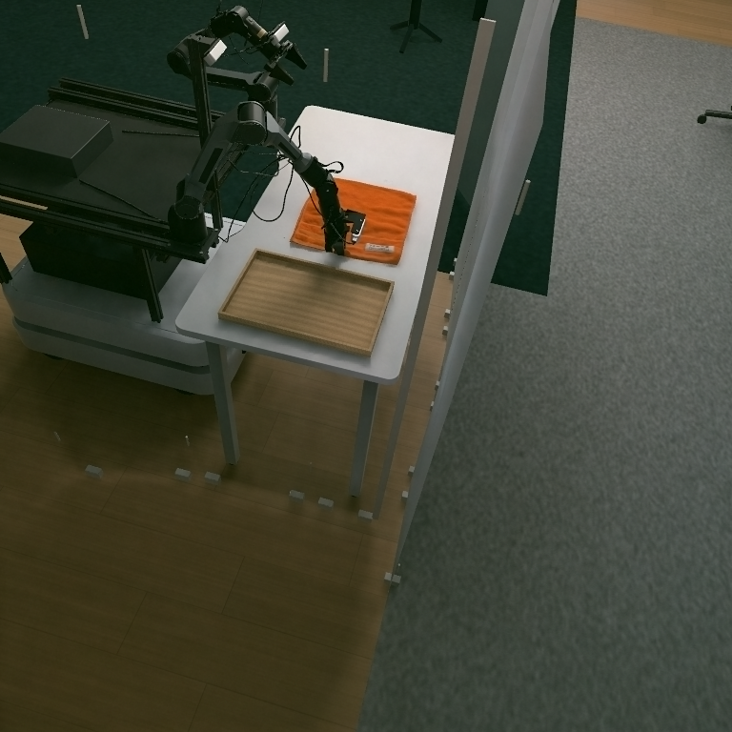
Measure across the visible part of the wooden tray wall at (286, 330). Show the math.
Physical size ≈ 40.0 cm
Edge pixels: (218, 313), (367, 351)
Apparent size = √((367 - 218)² + (351 - 313)²) = 154 px
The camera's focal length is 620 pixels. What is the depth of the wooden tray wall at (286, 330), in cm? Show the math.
Distance = focal length × physical size / apparent size = 620 × 40.0 / 154 = 161.0 cm
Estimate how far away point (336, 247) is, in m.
1.791
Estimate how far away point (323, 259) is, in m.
1.810
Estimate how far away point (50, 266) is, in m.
2.180
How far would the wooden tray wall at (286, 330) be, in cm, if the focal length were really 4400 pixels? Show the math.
Distance = focal length × physical size / apparent size = 4400 × 40.0 / 154 = 1142.9 cm
